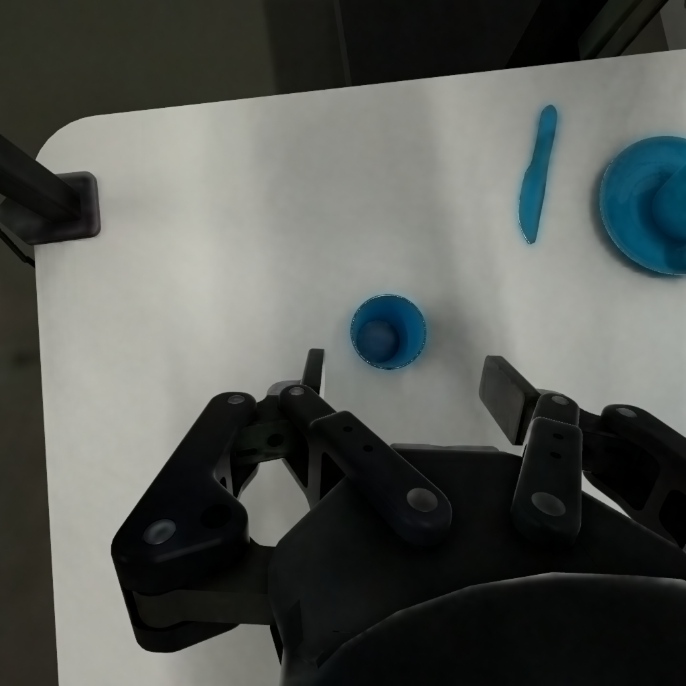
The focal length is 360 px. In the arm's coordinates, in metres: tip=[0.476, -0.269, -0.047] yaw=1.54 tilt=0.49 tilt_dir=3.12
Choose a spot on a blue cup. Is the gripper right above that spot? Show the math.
Blue cup: pixel (374, 337)
Spot straight below the gripper: (389, 365)
Error right in the image ~ -0.006 m
Error up in the image ~ 0.020 m
Image right, in the arm's axes = (cos(yaw), sin(yaw)) = (cos(1.54), sin(1.54)) = (0.031, 1.000)
Image up, in the arm's axes = (-sin(yaw), cos(yaw)) = (-1.000, 0.031)
Move = error right * image right + error up * image up = -0.006 * (0.031, 1.000) + 0.020 * (-1.000, 0.031) = (-0.020, -0.005) m
Target = tip + move = (0.476, -0.269) + (-0.020, -0.005) = (0.456, -0.274) m
Distance to move = sqrt((-0.020)**2 + (-0.005)**2) = 0.021 m
Lined up (within 0.02 m)? 0.021 >= 0.02, so no
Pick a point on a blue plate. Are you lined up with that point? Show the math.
Blue plate: pixel (646, 157)
Spot straight below the gripper: (389, 365)
Error right in the image ~ 0.184 m
Error up in the image ~ 0.155 m
Image right, in the arm's axes = (cos(yaw), sin(yaw)) = (cos(1.54), sin(1.54)) = (0.031, 1.000)
Image up, in the arm's axes = (-sin(yaw), cos(yaw)) = (-1.000, 0.031)
Move = error right * image right + error up * image up = 0.184 * (0.031, 1.000) + 0.155 * (-1.000, 0.031) = (-0.149, 0.189) m
Target = tip + move = (0.476, -0.269) + (-0.149, 0.189) = (0.327, -0.080) m
Distance to move = sqrt((-0.149)**2 + 0.189**2) = 0.241 m
Lined up (within 0.02 m)? 0.241 >= 0.02, so no
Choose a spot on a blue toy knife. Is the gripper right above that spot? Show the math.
Blue toy knife: pixel (536, 197)
Spot straight below the gripper: (389, 365)
Error right in the image ~ 0.107 m
Error up in the image ~ 0.123 m
Image right, in the arm's axes = (cos(yaw), sin(yaw)) = (cos(1.54), sin(1.54)) = (0.031, 1.000)
Image up, in the arm's axes = (-sin(yaw), cos(yaw)) = (-1.000, 0.031)
Move = error right * image right + error up * image up = 0.107 * (0.031, 1.000) + 0.123 * (-1.000, 0.031) = (-0.120, 0.111) m
Target = tip + move = (0.476, -0.269) + (-0.120, 0.111) = (0.356, -0.158) m
Distance to move = sqrt((-0.120)**2 + 0.111**2) = 0.163 m
Lined up (within 0.02 m)? 0.163 >= 0.02, so no
